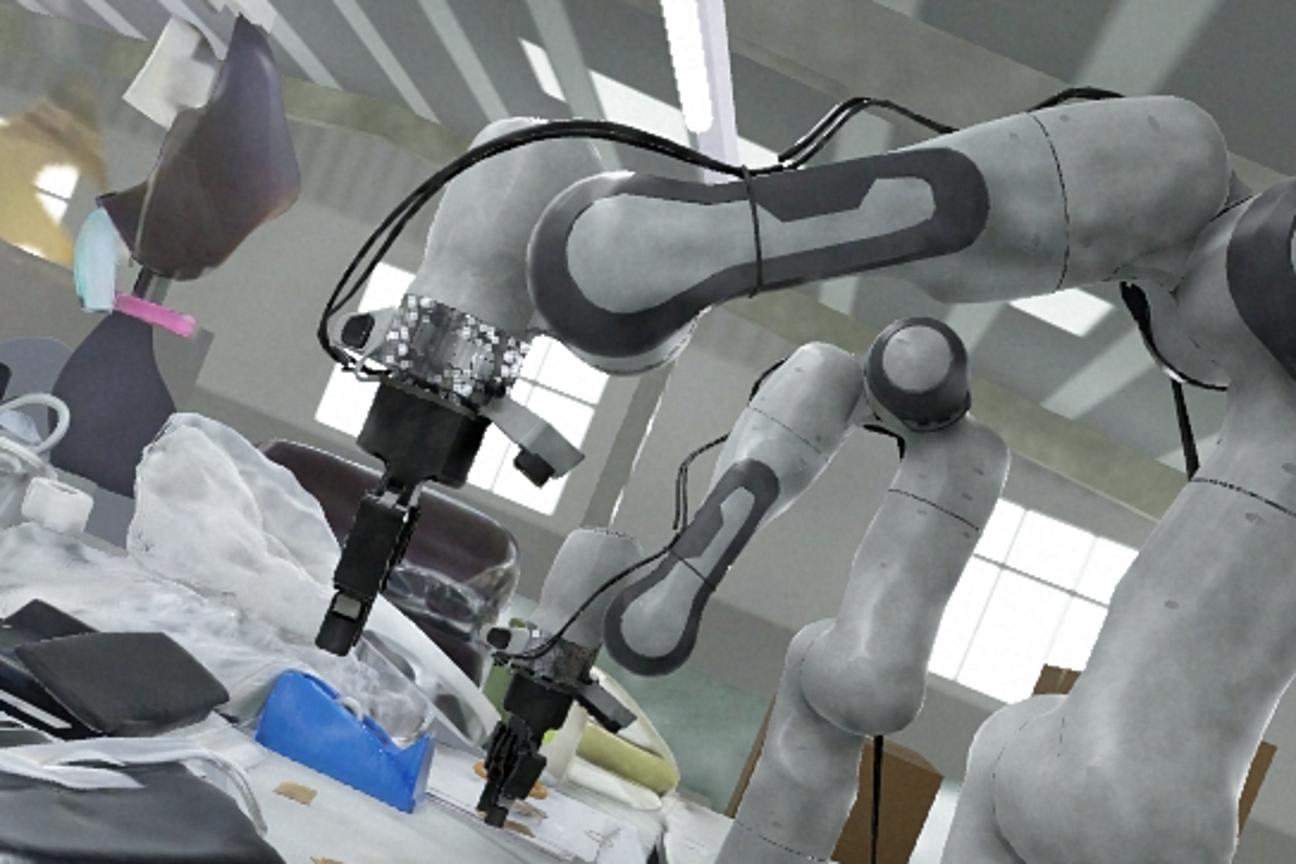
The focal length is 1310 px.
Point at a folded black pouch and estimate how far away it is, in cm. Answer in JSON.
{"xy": [144, 679], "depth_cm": 134.7}
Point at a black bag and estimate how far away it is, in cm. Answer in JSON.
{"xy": [65, 807], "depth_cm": 82.5}
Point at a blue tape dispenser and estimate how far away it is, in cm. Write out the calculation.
Location: (304, 714)
Edge pixels: (267, 703), (429, 775)
Apparent size = sqrt((429 - 267)**2 + (775 - 703)**2) = 177 px
Actual size ~ 20.9 cm
Depth = focal length * actual size / apparent size = 1310 * 20.9 / 177 = 154.7 cm
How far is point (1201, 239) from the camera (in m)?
0.78
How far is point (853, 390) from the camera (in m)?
1.41
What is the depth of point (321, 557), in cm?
191.5
